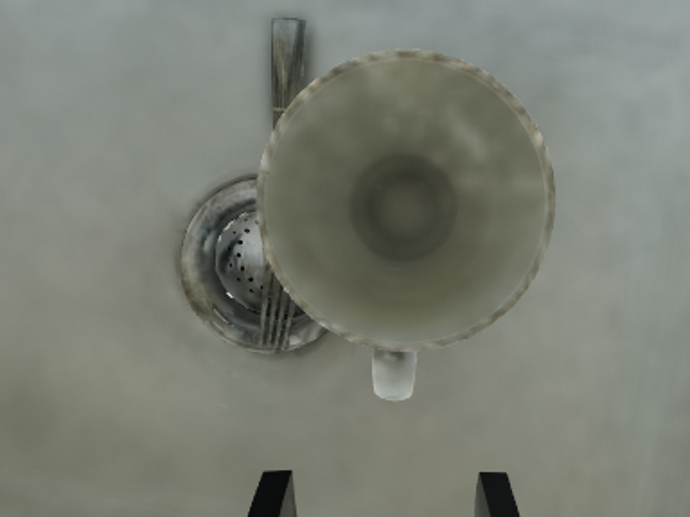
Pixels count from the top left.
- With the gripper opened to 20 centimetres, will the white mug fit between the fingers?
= yes
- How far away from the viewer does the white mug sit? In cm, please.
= 27.7
